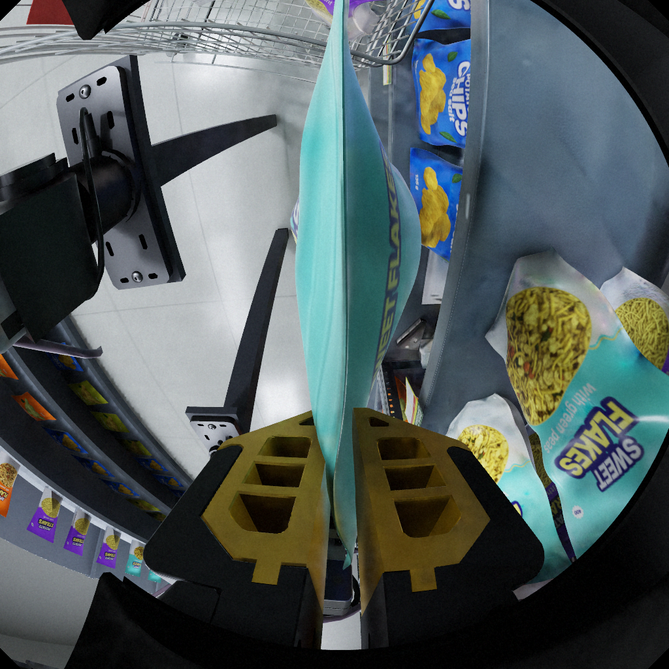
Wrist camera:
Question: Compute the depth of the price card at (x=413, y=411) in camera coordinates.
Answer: 49.2 cm.

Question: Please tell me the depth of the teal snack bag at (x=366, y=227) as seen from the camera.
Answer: 7.9 cm.

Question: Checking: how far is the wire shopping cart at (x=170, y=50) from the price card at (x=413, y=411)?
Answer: 79.5 cm.

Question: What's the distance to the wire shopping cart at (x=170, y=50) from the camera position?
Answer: 35.9 cm.

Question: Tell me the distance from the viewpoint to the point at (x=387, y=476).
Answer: 6.2 cm.

